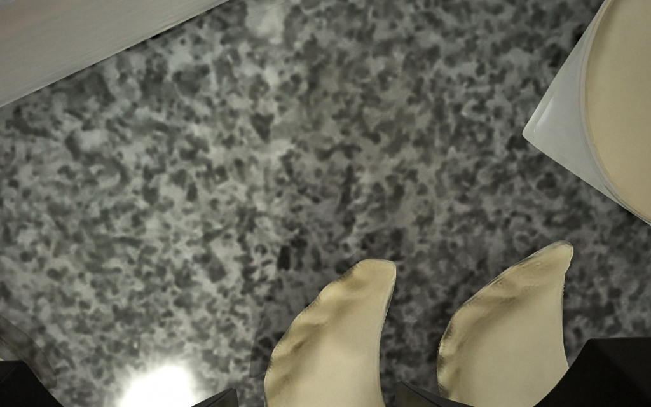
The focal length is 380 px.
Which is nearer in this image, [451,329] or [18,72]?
[18,72]

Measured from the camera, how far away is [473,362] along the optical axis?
0.479 feet

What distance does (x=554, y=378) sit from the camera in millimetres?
135

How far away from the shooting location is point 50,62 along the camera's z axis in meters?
0.122

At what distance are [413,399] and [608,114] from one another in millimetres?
124

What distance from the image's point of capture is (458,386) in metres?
0.148

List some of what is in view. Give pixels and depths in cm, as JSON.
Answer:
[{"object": "uncooked empanada", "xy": [331, 370], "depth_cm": 13.9}]

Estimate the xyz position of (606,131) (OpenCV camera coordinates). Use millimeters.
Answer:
(105, -27, 143)

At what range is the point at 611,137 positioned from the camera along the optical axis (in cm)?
14.3

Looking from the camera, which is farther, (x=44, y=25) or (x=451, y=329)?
(x=451, y=329)

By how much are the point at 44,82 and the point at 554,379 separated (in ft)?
0.685

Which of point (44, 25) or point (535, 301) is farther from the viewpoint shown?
point (535, 301)

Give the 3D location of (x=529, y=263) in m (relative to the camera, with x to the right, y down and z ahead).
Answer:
(0.076, 0.022, 0.143)

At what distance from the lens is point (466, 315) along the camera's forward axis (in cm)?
14.7

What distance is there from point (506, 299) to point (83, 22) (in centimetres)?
16.4

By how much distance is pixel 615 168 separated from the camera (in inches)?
5.69

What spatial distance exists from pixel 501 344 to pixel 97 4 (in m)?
0.167

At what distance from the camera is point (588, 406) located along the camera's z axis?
0.161ft
